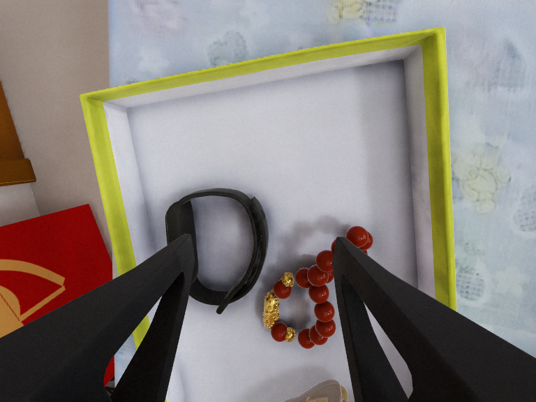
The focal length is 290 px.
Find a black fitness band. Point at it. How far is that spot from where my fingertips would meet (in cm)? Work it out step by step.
Where the fingertips would meet: pixel (263, 247), depth ~ 11.7 cm
Black fitness band: pixel (179, 211), depth ~ 15.4 cm
Forward = object depth - fingertip depth = 15.4 - 11.7 = 3.7 cm
Right of the fingertips ~ -4.6 cm
Down from the fingertips ~ -1.3 cm
Straight-line distance = sqrt(forward**2 + right**2 + down**2) = sqrt(3.7**2 + (-4.6)**2 + (-1.3)**2) = 6.0 cm
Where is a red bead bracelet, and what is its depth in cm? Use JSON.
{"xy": [319, 279], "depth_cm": 13.9}
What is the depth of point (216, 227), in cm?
17.0
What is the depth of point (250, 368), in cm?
18.5
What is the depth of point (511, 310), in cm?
15.4
